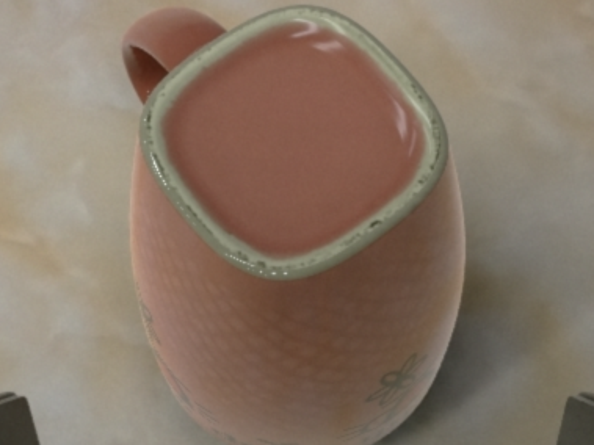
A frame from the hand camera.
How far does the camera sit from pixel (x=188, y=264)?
6.6 inches
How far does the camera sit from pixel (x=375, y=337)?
7.0 inches
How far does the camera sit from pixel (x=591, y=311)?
9.7 inches
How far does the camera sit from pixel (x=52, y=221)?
10.1 inches
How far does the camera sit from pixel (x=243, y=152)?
6.5 inches
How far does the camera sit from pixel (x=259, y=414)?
7.8 inches
